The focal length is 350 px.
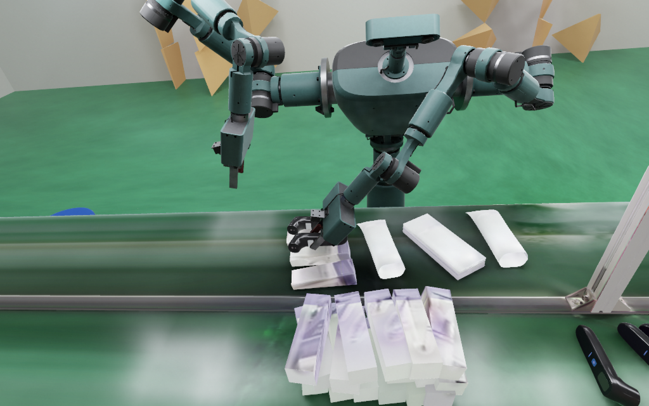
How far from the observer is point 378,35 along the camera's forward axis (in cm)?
74.2

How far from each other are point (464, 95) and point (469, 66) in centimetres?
20.9

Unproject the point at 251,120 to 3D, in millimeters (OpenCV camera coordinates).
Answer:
(-162, -185, 795)

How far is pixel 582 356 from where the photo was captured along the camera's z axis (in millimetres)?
698

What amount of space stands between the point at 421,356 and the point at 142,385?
567 millimetres

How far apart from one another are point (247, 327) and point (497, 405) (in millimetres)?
529

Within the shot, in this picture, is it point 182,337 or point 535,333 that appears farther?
point 182,337

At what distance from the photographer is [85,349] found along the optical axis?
81.3 centimetres

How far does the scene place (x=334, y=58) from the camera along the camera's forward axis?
37.27 inches

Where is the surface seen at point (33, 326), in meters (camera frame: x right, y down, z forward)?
(-0.722, 0.306, 0.880)

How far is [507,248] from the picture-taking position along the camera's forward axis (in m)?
0.876

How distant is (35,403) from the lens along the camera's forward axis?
0.719 meters

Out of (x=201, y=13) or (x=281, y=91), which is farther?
(x=281, y=91)

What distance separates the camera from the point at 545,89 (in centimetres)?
93.2

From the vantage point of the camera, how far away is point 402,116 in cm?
102.7

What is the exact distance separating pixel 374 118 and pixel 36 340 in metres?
1.029

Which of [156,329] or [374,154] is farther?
[374,154]
